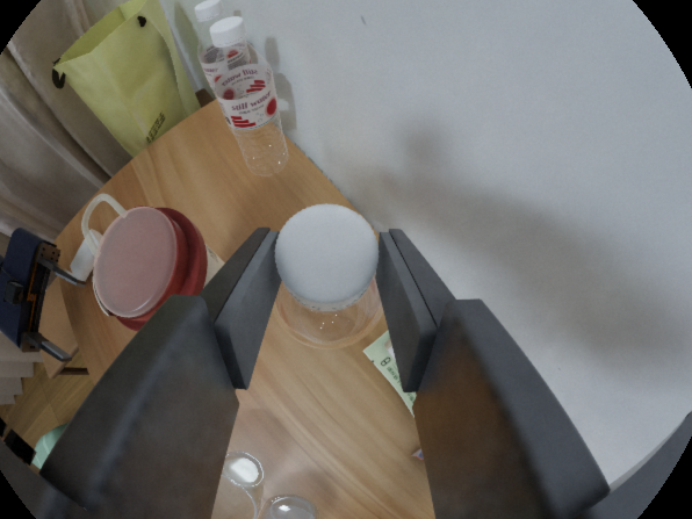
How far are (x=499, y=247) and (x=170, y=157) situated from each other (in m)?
0.467

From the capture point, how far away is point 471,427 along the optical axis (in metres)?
0.027

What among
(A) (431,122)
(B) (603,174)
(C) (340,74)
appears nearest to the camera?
(B) (603,174)

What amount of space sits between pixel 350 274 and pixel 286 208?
28.9 cm

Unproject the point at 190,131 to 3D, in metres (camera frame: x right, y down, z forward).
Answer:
(-0.261, -0.218, 0.375)

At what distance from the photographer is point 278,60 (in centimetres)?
24.4

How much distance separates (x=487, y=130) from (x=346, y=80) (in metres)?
0.125

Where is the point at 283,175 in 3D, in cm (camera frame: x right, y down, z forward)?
(-8.5, -11.5, 35.7)

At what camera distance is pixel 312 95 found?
9.69 inches

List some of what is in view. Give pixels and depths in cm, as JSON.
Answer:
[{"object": "yellow green bag", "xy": [138, 50], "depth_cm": 25.1}, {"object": "water bottle", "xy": [260, 129], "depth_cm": 26.4}]

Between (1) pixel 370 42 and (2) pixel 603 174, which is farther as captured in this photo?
(1) pixel 370 42

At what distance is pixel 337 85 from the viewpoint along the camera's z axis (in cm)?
20.3

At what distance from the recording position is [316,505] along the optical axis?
0.794 ft

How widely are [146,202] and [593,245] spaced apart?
504mm

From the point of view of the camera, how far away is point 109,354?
0.892 ft

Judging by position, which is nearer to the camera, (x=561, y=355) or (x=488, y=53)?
(x=488, y=53)

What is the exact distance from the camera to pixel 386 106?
0.582ft

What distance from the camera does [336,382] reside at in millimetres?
290
